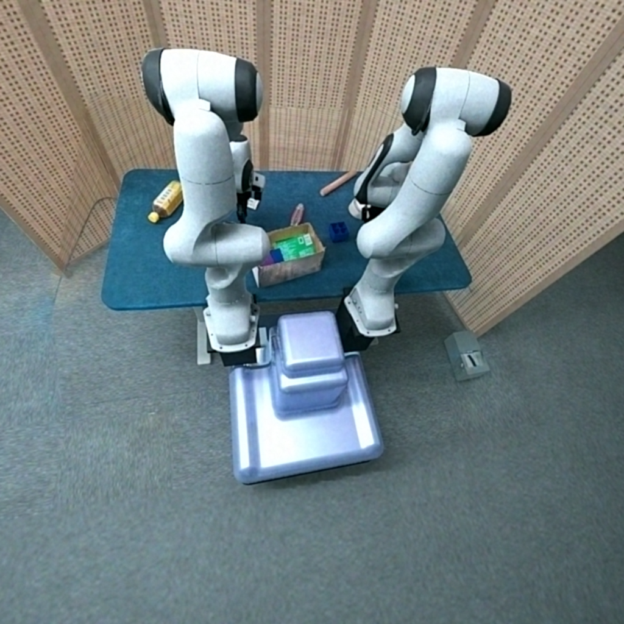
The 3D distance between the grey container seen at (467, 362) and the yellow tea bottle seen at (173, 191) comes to 6ft.
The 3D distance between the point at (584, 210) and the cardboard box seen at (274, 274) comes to 4ft.
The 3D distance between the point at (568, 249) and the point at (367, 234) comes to 4ft.
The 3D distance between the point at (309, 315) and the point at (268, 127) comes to 5ft.
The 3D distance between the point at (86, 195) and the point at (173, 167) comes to 2ft.
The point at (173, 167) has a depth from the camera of 7ft.
